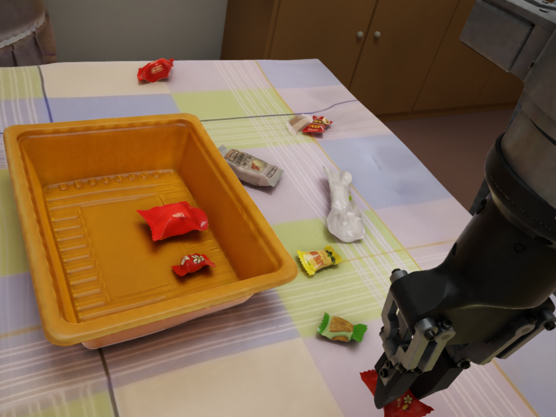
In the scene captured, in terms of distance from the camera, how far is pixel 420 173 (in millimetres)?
678

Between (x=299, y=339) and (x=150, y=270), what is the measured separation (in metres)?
0.154

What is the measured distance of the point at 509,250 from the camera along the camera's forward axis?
0.719 ft

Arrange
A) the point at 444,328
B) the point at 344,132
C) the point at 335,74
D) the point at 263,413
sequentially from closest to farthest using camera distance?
the point at 444,328 → the point at 263,413 → the point at 344,132 → the point at 335,74

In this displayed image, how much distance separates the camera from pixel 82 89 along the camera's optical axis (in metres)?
0.671

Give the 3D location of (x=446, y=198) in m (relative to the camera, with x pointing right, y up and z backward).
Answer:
(0.220, 0.013, -0.649)

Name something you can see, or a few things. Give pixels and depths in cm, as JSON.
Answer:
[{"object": "white snack pack", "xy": [352, 229], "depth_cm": 55.7}, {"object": "green wrapped candy", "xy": [338, 330], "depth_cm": 44.4}, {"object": "red packet", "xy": [188, 216], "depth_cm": 48.8}, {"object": "yellow wrapped candy", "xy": [314, 264], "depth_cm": 50.5}, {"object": "grey snack packet", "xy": [254, 167], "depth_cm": 58.5}]

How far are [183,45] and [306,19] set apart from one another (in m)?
0.586

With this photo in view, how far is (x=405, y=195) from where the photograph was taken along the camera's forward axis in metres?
0.638

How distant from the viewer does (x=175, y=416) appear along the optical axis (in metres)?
0.372

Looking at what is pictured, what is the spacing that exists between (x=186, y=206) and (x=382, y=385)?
269 mm

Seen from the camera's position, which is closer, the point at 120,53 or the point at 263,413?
the point at 263,413

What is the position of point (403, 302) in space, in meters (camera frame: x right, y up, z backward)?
(0.063, -0.047, -0.250)

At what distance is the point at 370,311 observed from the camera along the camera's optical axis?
1.592ft

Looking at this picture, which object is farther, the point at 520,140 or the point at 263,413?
the point at 263,413

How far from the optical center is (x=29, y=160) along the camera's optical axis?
48.1 centimetres

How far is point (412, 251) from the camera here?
1.833 feet

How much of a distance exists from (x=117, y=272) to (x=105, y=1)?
1625 mm
